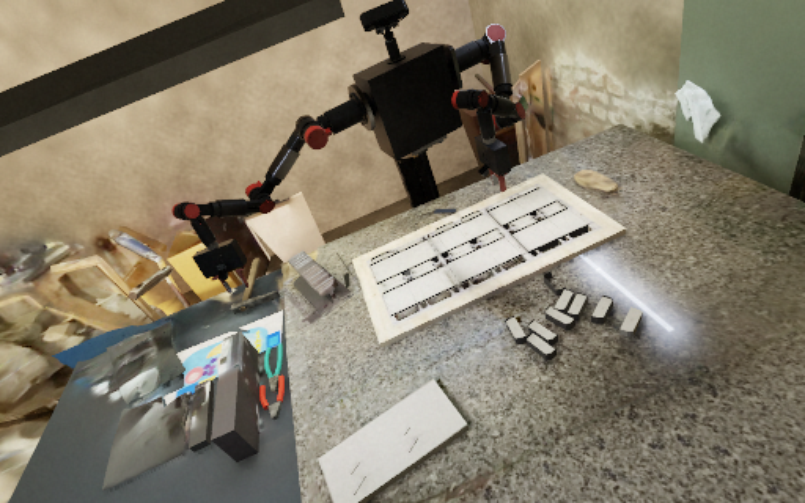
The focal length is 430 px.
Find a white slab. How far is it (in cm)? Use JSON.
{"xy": [425, 415], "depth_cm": 89.4}
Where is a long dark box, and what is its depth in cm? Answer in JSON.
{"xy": [238, 370], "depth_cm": 107.9}
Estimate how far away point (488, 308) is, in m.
1.09
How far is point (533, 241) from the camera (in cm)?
120.7
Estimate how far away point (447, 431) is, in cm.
85.2
